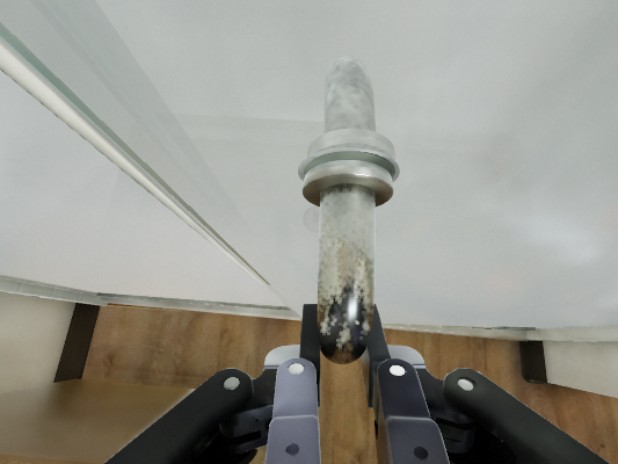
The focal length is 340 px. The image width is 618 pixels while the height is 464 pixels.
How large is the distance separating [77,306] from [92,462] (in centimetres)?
82.0

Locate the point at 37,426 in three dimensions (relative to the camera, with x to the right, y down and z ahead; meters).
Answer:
(-0.487, 0.350, 0.628)

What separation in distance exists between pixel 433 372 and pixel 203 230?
1195 mm

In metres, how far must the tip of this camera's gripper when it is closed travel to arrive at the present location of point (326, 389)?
1.13

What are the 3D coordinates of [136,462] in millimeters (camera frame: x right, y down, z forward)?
(-38, 51, 77)

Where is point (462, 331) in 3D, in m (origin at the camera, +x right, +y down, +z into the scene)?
(0.536, 0.345, 1.150)

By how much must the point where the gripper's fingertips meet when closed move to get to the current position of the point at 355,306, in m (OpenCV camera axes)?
(0.000, -0.018, -0.047)

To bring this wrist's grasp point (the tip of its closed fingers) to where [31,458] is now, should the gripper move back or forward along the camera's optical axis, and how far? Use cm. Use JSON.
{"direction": "forward", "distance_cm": 35.3}

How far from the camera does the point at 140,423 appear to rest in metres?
0.68

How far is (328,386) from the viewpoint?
1165 millimetres

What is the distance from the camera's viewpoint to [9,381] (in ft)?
3.11

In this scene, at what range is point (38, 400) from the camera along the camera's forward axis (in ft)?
2.64

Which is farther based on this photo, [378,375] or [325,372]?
[325,372]

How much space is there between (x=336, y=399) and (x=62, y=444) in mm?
809

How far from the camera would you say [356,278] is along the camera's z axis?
101 millimetres

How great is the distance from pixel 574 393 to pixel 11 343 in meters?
1.75

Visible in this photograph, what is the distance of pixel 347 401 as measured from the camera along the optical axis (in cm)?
114.8

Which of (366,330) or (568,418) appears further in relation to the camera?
(568,418)

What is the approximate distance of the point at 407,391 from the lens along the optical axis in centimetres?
9.4

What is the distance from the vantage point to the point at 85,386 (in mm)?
999

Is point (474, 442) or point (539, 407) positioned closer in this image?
point (474, 442)

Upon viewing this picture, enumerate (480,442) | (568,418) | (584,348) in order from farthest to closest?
1. (568,418)
2. (584,348)
3. (480,442)

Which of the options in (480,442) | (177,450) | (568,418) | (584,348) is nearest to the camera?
(177,450)

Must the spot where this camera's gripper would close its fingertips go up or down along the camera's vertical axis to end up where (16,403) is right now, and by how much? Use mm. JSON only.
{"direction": "down", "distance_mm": 336}

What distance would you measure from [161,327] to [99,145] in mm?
1295

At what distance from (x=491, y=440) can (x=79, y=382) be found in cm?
128.9

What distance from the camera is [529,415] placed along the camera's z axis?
0.09 metres
